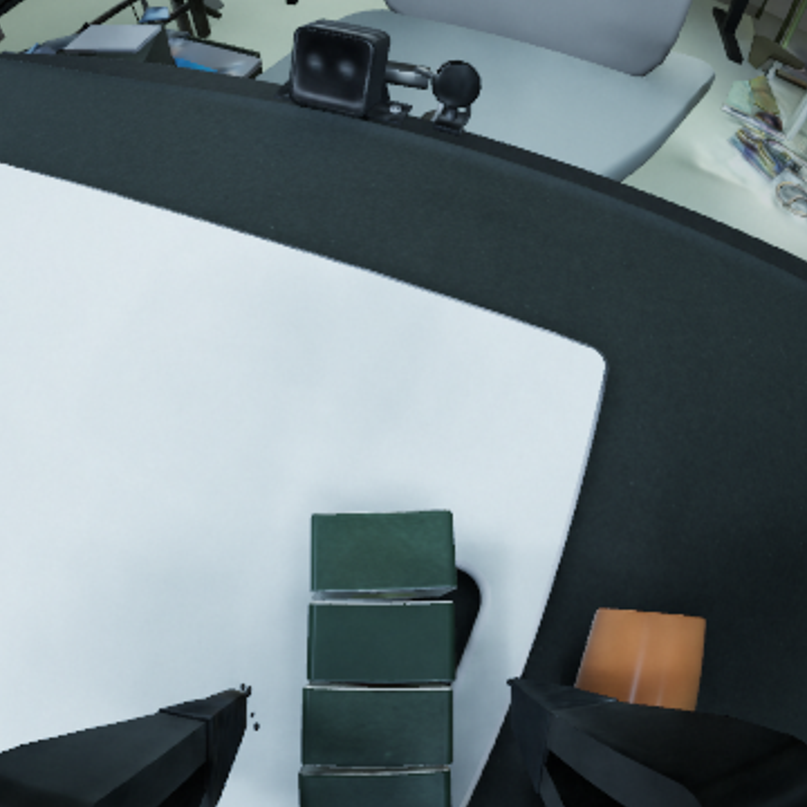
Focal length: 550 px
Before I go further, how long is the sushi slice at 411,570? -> 37 mm
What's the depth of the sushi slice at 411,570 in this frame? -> 131 mm
